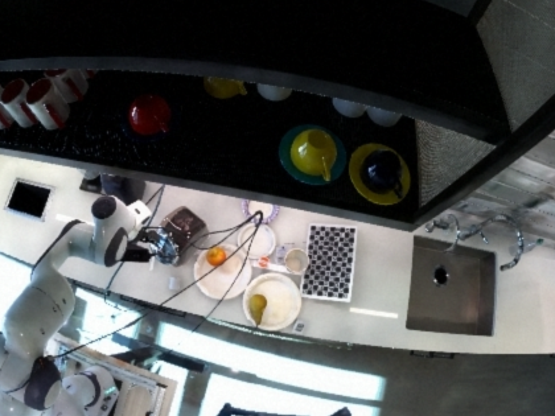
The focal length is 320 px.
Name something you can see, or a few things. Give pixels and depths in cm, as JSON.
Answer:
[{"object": "yellow cup", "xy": [317, 153], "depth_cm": 61.3}, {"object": "white plate", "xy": [278, 292], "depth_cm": 122.0}, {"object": "checkered calibration board", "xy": [319, 283], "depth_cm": 121.9}, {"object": "navy cup", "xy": [385, 168], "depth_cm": 61.1}]

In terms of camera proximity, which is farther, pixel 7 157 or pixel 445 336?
pixel 7 157

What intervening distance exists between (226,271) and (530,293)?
5.081 feet

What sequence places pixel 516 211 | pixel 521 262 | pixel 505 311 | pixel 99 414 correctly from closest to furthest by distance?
pixel 99 414 < pixel 516 211 < pixel 505 311 < pixel 521 262

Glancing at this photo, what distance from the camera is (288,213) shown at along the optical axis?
4.394ft

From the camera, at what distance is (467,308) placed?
1410 mm

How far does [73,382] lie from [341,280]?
1006 millimetres

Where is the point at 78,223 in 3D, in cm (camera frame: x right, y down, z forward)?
(-51.5, 4.1, 73.2)

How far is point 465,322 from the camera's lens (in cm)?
138.4

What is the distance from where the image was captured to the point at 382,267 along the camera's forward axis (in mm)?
1293

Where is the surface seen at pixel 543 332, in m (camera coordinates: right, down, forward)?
(1.444, 0.635, 1.241)

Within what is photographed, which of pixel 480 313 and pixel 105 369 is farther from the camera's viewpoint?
pixel 480 313

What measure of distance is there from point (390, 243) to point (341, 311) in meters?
0.36

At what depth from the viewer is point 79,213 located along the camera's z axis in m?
1.25

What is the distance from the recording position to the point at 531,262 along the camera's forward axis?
1370 mm

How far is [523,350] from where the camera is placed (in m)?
1.20

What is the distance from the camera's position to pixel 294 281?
1242mm

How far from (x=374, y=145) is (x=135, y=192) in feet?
3.08
